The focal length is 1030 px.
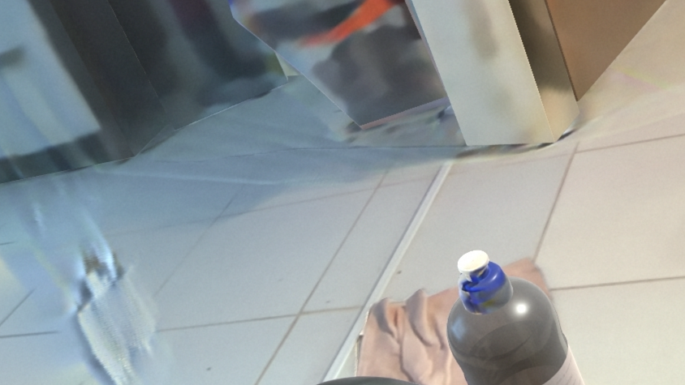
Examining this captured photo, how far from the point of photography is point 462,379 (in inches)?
56.05

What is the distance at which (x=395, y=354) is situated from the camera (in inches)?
60.53

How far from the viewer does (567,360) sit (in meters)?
0.527

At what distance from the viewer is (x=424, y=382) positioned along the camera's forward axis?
1447 mm

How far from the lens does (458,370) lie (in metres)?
1.445

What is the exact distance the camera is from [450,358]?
4.851 feet

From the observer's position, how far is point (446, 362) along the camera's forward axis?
1.473m

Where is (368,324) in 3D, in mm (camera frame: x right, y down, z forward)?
(42, 213, 1642)

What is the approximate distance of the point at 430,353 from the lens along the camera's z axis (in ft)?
4.948

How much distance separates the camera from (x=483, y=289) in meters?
0.505

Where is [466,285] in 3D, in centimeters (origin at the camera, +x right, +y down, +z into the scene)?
(6.2, 4.6, 51.0)
